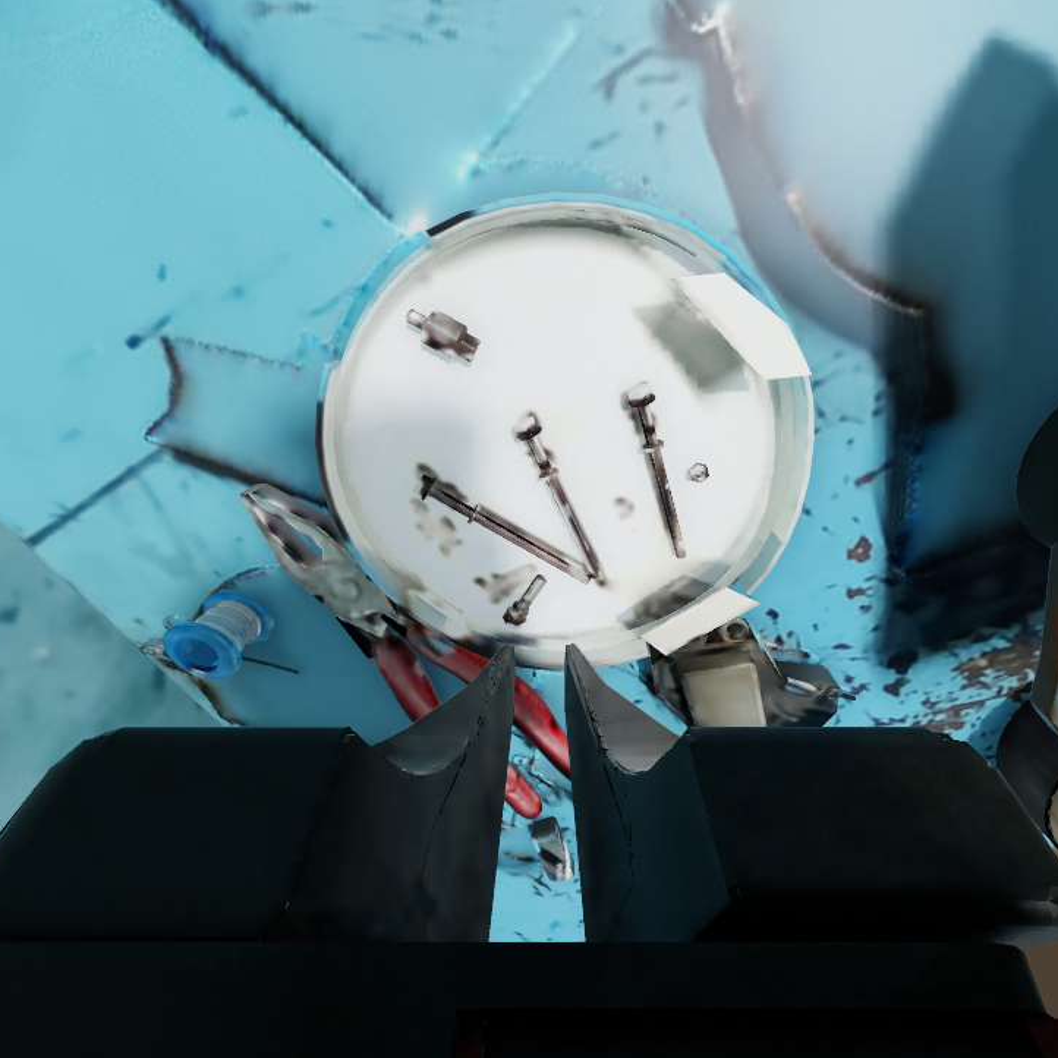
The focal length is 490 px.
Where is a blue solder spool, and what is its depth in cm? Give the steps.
Position in the image: (219, 651)
Edge pixels: (225, 590), (232, 675)
Span in the image = √((232 − 225)² + (675 − 590)²) = 85 px
Physical span ≈ 3.7 cm
Distance from the camera = focal length × physical span / span in the image = 490 × 3.7 / 85 = 21.3 cm
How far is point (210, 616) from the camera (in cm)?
20.6
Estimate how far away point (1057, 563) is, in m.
0.136
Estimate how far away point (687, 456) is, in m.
0.177
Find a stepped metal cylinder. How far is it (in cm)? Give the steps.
Position in the image: (434, 328)
Edge pixels: (407, 313), (477, 352)
Span in the image = √((477 − 407)² + (352 − 313)²) = 80 px
Physical span ≈ 2.5 cm
Distance from the camera = focal length × physical span / span in the image = 490 × 2.5 / 80 = 15.3 cm
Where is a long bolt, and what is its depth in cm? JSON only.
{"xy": [494, 526], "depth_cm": 18.7}
